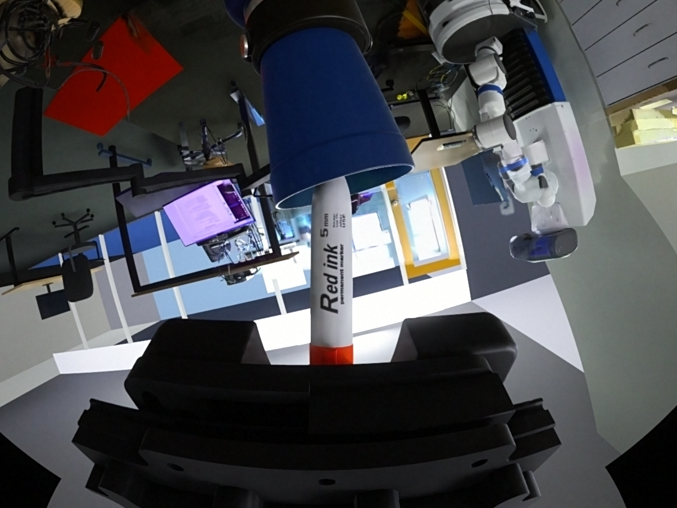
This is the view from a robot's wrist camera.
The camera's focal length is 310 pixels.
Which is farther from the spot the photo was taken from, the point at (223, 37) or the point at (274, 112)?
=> point at (223, 37)
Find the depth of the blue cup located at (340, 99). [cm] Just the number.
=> 12.3
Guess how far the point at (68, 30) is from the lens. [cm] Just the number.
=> 66.9
